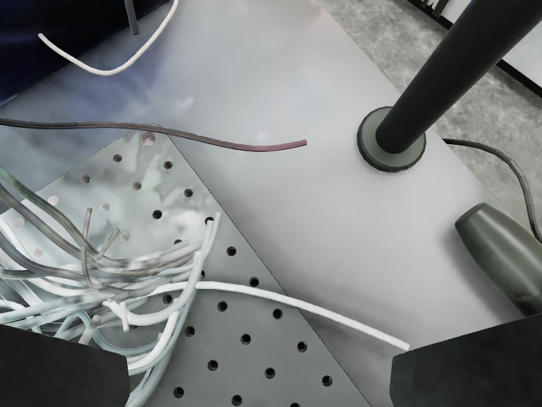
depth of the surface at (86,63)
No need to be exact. 32 centimetres
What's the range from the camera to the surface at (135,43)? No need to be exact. 32 centimetres
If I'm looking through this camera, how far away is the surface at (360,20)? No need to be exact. 147 centimetres
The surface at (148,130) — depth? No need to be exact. 24 centimetres
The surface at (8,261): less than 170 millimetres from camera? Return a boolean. false
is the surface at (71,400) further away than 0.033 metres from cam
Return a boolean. true
